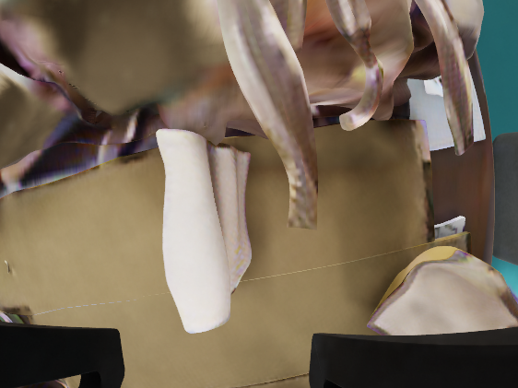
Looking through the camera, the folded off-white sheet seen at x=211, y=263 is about 136 mm away.
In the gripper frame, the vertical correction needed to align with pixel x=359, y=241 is 14 mm up.
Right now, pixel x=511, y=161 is 400 mm from the gripper tips.
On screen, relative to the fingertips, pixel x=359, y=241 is higher.
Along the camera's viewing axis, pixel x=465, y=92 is 89 mm out.
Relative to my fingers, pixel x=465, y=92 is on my right.
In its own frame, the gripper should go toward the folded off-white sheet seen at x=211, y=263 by 7 mm to the left and 14 mm up.
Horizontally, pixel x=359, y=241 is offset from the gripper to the right.
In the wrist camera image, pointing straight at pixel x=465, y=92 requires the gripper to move up.
